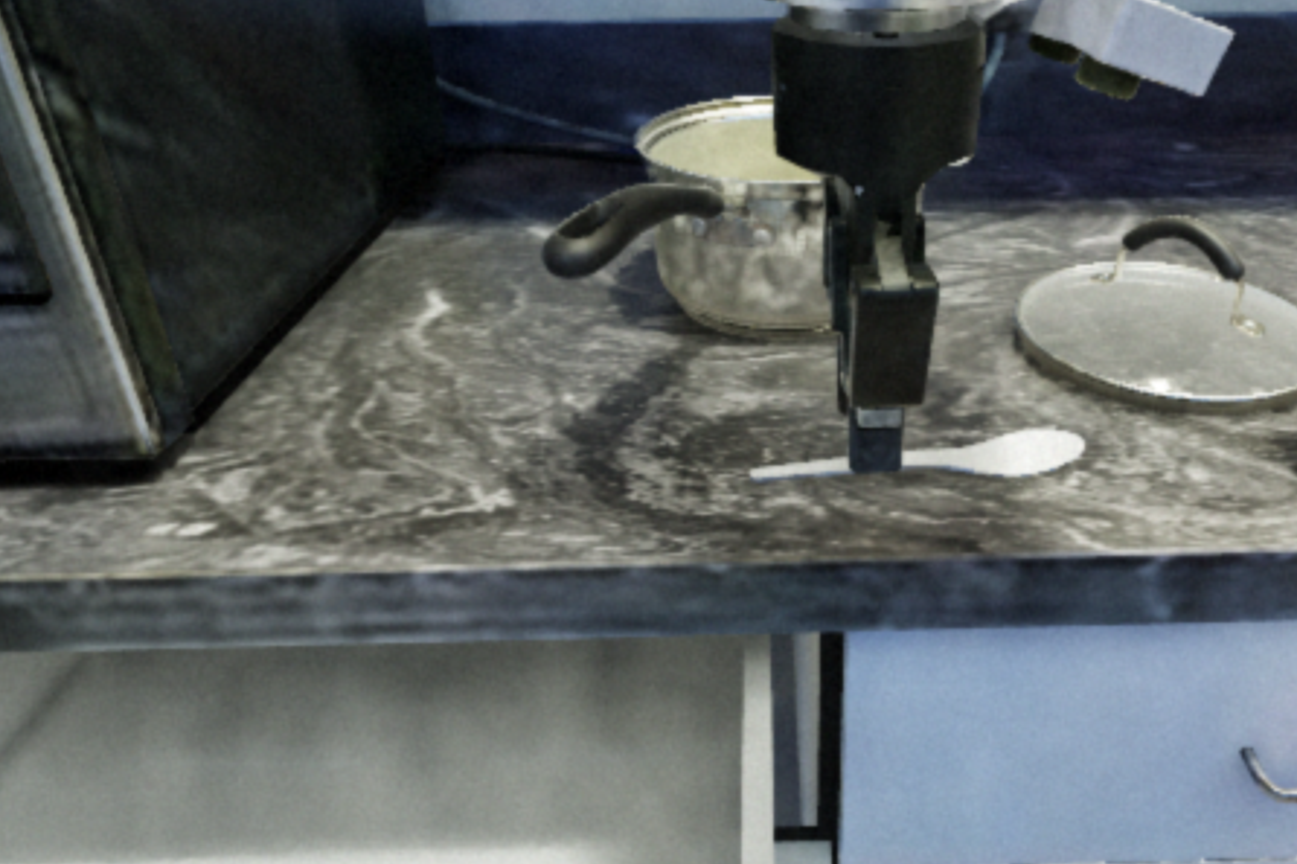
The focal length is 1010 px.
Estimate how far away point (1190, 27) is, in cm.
30.5
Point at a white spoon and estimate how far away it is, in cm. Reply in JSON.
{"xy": [1036, 443], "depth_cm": 46.9}
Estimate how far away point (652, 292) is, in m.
0.63
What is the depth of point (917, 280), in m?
0.33
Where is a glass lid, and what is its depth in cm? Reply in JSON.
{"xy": [1164, 344], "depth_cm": 52.1}
